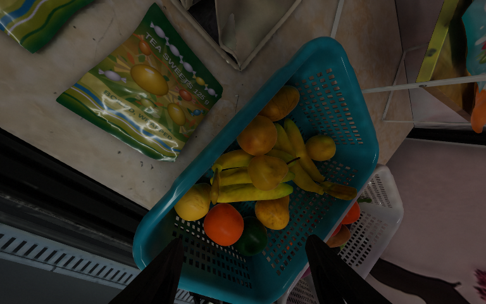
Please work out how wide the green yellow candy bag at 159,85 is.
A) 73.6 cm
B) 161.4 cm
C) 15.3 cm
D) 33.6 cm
C)
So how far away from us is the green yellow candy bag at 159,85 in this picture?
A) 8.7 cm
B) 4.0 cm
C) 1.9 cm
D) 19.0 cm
D)
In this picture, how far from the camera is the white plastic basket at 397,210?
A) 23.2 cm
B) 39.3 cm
B)
